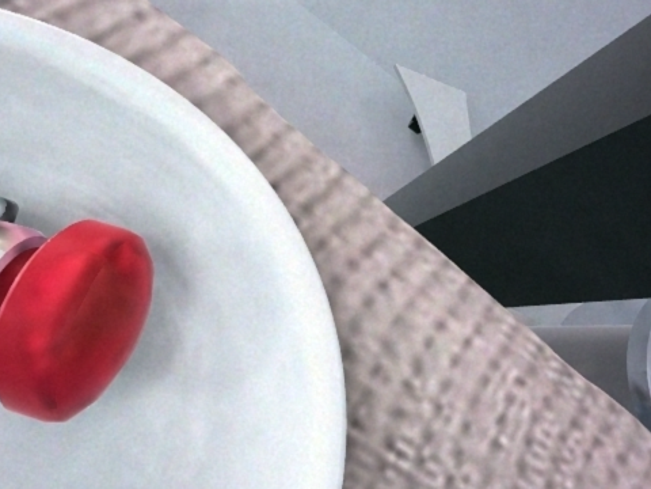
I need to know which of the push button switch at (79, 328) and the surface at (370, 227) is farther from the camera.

The surface at (370, 227).

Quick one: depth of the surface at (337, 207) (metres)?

About 0.133 meters.

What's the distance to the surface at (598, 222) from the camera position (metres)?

About 0.289 meters.

